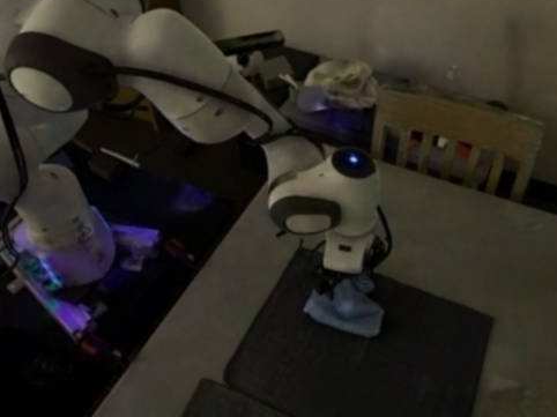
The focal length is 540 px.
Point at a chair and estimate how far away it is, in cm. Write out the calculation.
Position in the image: (425, 108)
Edge pixels: (374, 114), (534, 164)
Span in the image = √((534 - 374)² + (164 - 114)²) = 168 px
Actual span ≈ 41.7 cm
Depth = focal length · actual span / span in the image = 540 · 41.7 / 168 = 134.0 cm
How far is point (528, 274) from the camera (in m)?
1.154
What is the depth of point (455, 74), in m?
2.104
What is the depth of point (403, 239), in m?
1.218
